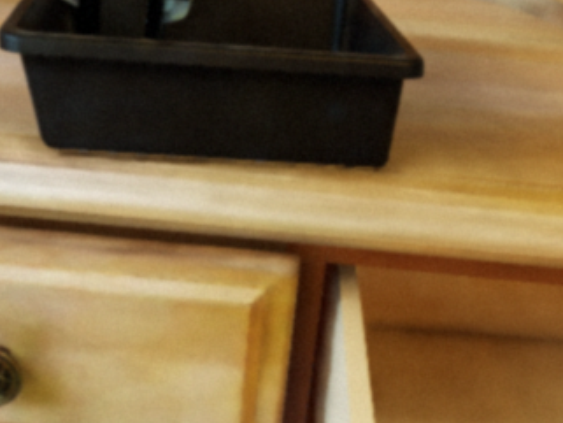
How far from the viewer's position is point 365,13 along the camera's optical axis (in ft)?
1.529

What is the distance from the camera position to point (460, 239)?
0.383m

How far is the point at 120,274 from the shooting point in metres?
0.402

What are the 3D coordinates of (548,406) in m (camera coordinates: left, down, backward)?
(-0.153, 0.112, -0.542)

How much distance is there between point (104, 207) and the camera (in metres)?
0.379

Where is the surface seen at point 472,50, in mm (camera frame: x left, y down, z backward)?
(-126, -107, -614)

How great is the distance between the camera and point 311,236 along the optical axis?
0.381 m

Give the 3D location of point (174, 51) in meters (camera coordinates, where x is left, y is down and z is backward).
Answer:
(0.043, -0.064, -0.366)

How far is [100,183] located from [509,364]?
311mm

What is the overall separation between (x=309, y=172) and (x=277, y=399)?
11.1 cm

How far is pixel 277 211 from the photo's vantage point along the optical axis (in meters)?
0.382

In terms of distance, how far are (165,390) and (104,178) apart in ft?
0.344

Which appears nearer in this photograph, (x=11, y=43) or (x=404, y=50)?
(x=11, y=43)

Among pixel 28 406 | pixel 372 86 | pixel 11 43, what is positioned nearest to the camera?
pixel 11 43

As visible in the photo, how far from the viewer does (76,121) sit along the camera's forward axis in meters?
0.376

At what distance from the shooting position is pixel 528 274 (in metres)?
0.420

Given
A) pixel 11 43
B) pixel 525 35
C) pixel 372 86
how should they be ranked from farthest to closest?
1. pixel 525 35
2. pixel 372 86
3. pixel 11 43

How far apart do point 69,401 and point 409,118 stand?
0.704 feet

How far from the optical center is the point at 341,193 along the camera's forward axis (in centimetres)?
38.5

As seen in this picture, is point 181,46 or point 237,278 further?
point 237,278

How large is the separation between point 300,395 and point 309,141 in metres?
0.133

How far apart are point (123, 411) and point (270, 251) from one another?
0.101 metres

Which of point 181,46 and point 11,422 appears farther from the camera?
point 11,422
